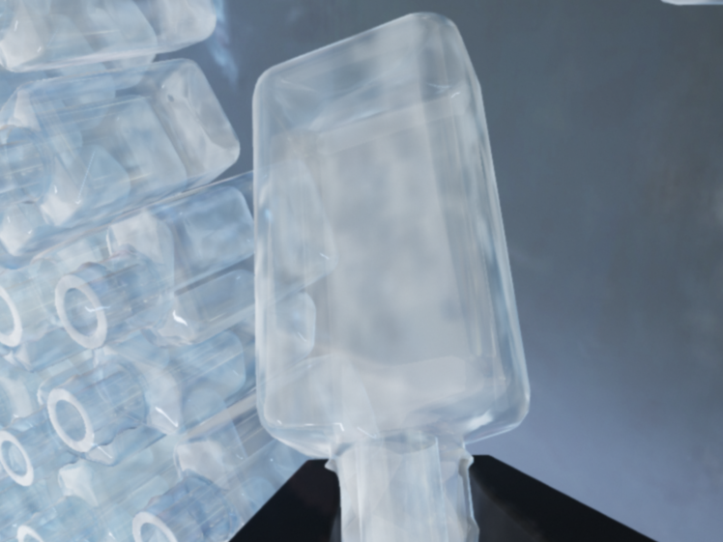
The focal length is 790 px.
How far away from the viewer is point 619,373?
0.639 ft

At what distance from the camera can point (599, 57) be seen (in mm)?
177

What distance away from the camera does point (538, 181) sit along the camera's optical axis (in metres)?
0.19

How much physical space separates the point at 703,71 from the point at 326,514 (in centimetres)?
12.7

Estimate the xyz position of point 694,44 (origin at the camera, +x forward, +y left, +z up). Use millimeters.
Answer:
(167, -65, 44)

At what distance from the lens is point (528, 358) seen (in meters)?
0.21

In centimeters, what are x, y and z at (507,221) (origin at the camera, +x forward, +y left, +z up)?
(19.9, -3.5, 1.2)

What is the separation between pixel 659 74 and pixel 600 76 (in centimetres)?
1.2

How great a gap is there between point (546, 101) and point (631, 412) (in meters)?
0.08

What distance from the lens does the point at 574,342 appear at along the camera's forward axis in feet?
0.65

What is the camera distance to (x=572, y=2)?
0.18m

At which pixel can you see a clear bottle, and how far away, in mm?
(339, 175), 113 mm

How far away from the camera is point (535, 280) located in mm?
199

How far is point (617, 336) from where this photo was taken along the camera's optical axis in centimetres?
19.2

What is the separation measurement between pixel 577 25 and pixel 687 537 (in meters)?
0.12
